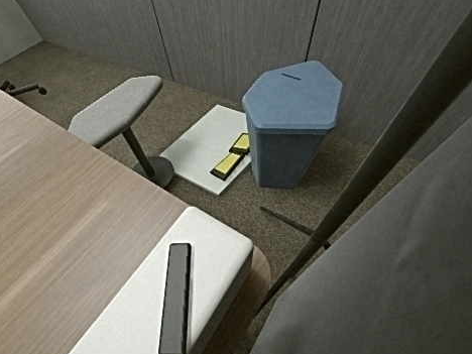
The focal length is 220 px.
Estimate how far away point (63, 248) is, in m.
0.193
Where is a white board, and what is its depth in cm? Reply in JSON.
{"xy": [216, 150], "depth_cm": 119.5}
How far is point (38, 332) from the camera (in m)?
0.160
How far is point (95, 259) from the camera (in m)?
0.183
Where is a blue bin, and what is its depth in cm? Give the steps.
Pixel: (284, 105)
Endpoints: (245, 95), (321, 144)
Apparent span = sqrt((321 - 245)**2 + (144 - 95)**2) = 90 px
Actual span ~ 30.7 cm
Depth = focal length * actual span / apparent span = 220 * 30.7 / 90 = 75.0 cm
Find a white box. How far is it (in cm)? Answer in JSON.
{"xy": [181, 298], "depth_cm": 10.3}
